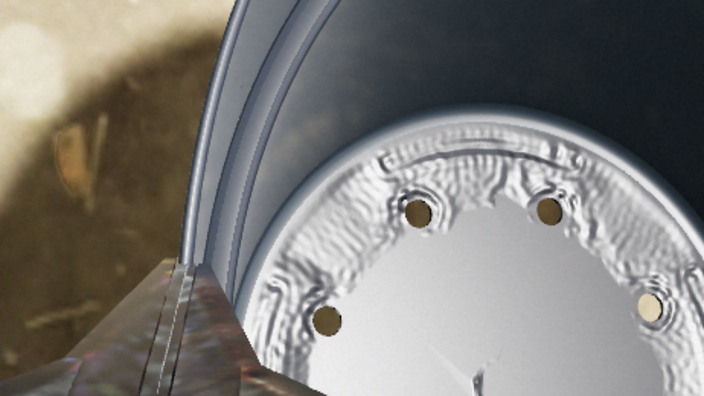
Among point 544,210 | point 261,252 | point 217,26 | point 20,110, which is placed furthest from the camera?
point 544,210

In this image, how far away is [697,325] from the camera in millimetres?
300

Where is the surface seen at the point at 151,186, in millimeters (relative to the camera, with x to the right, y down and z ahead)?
(-65, -4, 336)

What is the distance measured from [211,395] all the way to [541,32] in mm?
199

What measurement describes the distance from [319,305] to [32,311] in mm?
101

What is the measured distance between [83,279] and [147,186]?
3.7 centimetres

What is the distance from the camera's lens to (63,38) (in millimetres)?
332

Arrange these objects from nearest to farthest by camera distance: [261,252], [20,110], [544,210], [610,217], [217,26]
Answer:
[261,252], [610,217], [20,110], [217,26], [544,210]

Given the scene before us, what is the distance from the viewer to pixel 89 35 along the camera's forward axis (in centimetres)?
33.5

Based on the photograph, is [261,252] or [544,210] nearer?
[261,252]

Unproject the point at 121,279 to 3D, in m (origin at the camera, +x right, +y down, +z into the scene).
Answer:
(-0.073, 0.026, 0.327)

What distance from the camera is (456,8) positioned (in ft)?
0.746

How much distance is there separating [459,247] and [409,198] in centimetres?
1.9

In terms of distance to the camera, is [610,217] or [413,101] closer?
[413,101]

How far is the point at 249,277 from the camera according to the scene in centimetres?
26.1

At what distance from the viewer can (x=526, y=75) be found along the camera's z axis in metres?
0.276

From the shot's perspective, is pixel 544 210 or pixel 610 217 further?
pixel 544 210

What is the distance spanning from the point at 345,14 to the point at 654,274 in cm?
16.2

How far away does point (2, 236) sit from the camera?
1.030ft

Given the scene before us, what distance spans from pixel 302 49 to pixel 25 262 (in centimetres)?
19.1

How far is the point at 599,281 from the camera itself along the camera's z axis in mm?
295

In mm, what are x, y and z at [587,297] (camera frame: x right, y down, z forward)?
(64, 27, 292)

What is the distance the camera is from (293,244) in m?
0.267
